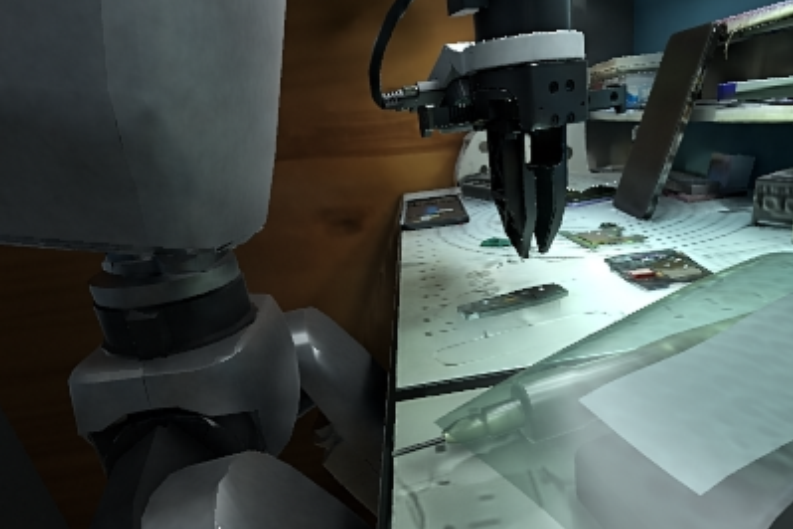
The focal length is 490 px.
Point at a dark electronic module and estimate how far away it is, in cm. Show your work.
Pixel: (525, 301)
Edge pixels: (459, 313), (566, 288)
Apparent span = √((566 - 459)² + (313 - 288)²) = 110 px
Actual span ≈ 6.8 cm
Distance = focal length · actual span / apparent span = 490 · 6.8 / 110 = 30.3 cm
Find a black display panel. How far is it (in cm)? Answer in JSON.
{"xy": [662, 104], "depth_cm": 44.2}
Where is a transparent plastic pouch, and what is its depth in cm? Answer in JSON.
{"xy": [629, 446], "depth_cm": 12.3}
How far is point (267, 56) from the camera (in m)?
0.286
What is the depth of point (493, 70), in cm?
24.2
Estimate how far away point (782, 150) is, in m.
0.467
